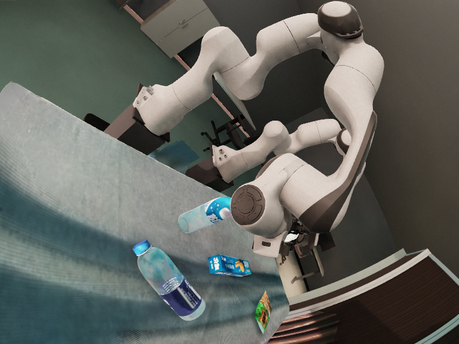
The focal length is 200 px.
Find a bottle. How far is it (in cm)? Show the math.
Position in the image: (192, 217)
Edges: (202, 204), (210, 225)
Size in pixels = sqrt((210 - 202)^2 + (225 - 204)^2) = 22 px
Real size: about 5.7 cm
Distance = focal length * real size / size in pixels = 200 * 5.7 / 22 = 51.8 cm
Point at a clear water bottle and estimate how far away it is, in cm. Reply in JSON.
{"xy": [169, 287], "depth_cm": 32.2}
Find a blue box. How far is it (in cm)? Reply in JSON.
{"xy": [222, 265], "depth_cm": 54.1}
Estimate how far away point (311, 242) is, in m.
0.688
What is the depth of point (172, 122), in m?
0.621
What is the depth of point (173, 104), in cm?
56.5
